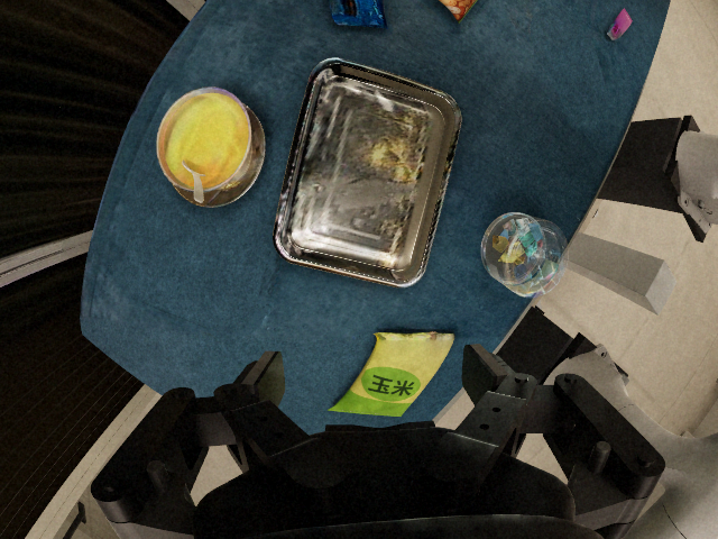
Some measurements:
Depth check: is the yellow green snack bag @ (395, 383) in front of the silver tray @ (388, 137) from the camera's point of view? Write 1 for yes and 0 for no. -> 0
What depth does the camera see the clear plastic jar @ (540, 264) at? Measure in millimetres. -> 352 mm
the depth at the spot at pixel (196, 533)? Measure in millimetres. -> 43 mm
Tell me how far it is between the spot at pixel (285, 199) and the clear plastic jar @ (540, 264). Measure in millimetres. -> 319 mm
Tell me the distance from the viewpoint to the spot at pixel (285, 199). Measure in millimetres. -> 372 mm
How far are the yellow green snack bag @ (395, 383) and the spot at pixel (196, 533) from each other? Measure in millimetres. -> 407 mm
